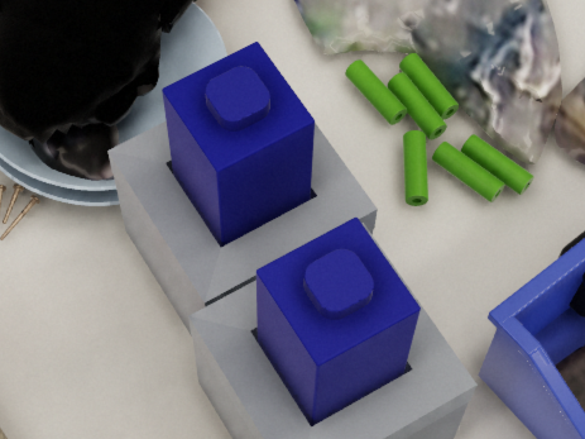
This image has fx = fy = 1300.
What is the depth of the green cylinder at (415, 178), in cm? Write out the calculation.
Actual span ≈ 4.1 cm
Endpoints: (414, 130), (416, 206)
Span in pixels = √((416 − 414)² + (206 − 130)²) = 76 px
Depth = focal length × actual span ÷ span in pixels = 1300 × 4.1 ÷ 76 = 70.1 cm
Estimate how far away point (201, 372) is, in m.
0.622
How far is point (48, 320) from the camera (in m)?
0.663
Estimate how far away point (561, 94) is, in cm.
71.0
